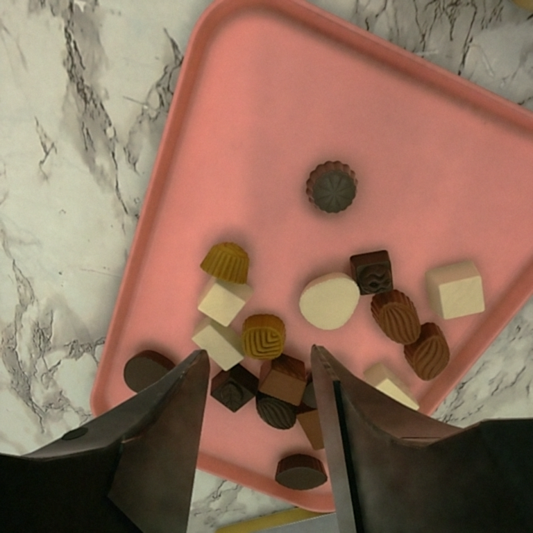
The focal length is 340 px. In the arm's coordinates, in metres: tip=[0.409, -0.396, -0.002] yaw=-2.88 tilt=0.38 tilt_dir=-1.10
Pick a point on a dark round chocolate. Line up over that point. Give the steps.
Dark round chocolate: pixel (325, 187)
Where the gripper would land: (273, 267)
Error right in the picture ≈ 0.031 m
Error up in the picture ≈ 0.051 m
Picture right, in the arm's axes = (cos(yaw), sin(yaw)) = (cos(-2.88), sin(-2.88)) = (-0.966, -0.259)
Picture up, in the arm's axes = (-sin(yaw), cos(yaw)) = (0.259, -0.966)
Move = error right * picture right + error up * picture up = 0.031 * (-0.966, -0.259) + 0.051 * (0.259, -0.966) = (-0.017, -0.057) m
Target = tip + move = (0.409, -0.396) + (-0.017, -0.057) = (0.392, -0.453) m
Distance to move = sqrt((-0.017)^2 + (-0.057)^2) = 0.059 m
Lined up to begin with (within 0.02 m)? 0.059 >= 0.02, so no
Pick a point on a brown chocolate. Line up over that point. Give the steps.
Brown chocolate: pixel (292, 379)
Where the gripper would land: (273, 267)
Error right in the picture ≈ 0.010 m
Error up in the picture ≈ -0.067 m
Picture right, in the arm's axes = (cos(yaw), sin(yaw)) = (cos(-2.88), sin(-2.88)) = (-0.966, -0.259)
Picture up, in the arm's axes = (-sin(yaw), cos(yaw)) = (0.259, -0.966)
Move = error right * picture right + error up * picture up = 0.010 * (-0.966, -0.259) + (-0.067) * (0.259, -0.966) = (-0.027, 0.062) m
Target = tip + move = (0.409, -0.396) + (-0.027, 0.062) = (0.382, -0.334) m
Distance to move = sqrt((-0.027)^2 + 0.062^2) = 0.068 m
Lined up to begin with (within 0.02 m)? 0.068 >= 0.02, so no
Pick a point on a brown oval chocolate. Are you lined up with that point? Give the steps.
Brown oval chocolate: pixel (432, 361)
Where the gripper would land: (273, 267)
Error right in the picture ≈ 0.096 m
Error up in the picture ≈ -0.059 m
Picture right, in the arm's axes = (cos(yaw), sin(yaw)) = (cos(-2.88), sin(-2.88)) = (-0.966, -0.259)
Picture up, in the arm's axes = (-sin(yaw), cos(yaw)) = (0.259, -0.966)
Move = error right * picture right + error up * picture up = 0.096 * (-0.966, -0.259) + (-0.059) * (0.259, -0.966) = (-0.108, 0.032) m
Target = tip + move = (0.409, -0.396) + (-0.108, 0.032) = (0.301, -0.364) m
Distance to move = sqrt((-0.108)^2 + 0.032^2) = 0.113 m
Lined up (within 0.02 m)? 0.113 >= 0.02, so no
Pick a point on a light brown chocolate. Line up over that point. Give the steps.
Light brown chocolate: pixel (226, 257)
Where the gripper would land: (273, 267)
Error right in the picture ≈ -0.024 m
Error up in the picture ≈ 0.016 m
Picture right, in the arm's axes = (cos(yaw), sin(yaw)) = (cos(-2.88), sin(-2.88)) = (-0.966, -0.259)
Picture up, in the arm's axes = (-sin(yaw), cos(yaw)) = (0.259, -0.966)
Move = error right * picture right + error up * picture up = -0.024 * (-0.966, -0.259) + 0.016 * (0.259, -0.966) = (0.027, -0.009) m
Target = tip + move = (0.409, -0.396) + (0.027, -0.009) = (0.436, -0.405) m
Distance to move = sqrt(0.027^2 + (-0.009)^2) = 0.028 m
Lined up to begin with (within 0.02 m)? 0.028 >= 0.02, so no
